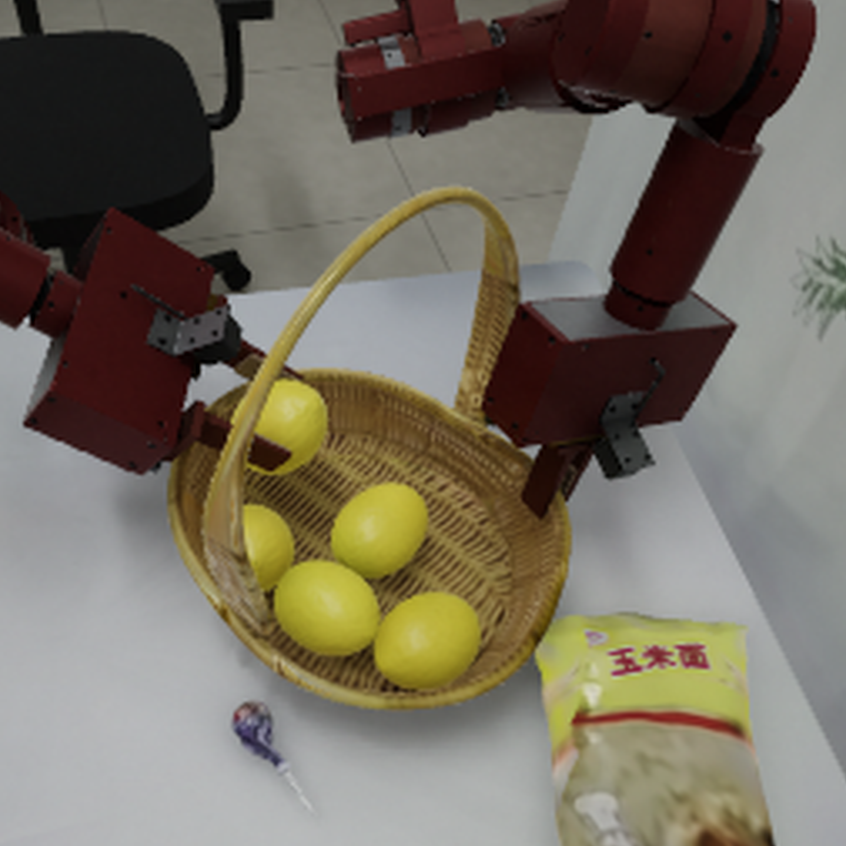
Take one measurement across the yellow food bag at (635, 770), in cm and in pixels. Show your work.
Real size ≈ 12.3 cm
Opposite edges: (555, 780), (755, 756)
Size in the image = √((755 − 555)² + (780 − 756)²) = 201 px
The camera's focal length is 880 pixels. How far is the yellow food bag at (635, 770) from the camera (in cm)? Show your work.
Distance from the camera = focal length × real size ÷ size in the image = 880 × 12.3 ÷ 201 = 53.9 cm
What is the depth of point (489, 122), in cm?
219.5
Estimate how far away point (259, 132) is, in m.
2.118
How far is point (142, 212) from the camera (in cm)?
124.2
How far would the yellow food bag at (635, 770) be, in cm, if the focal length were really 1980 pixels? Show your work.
Distance from the camera = focal length × real size ÷ size in the image = 1980 × 12.3 ÷ 201 = 121.2 cm
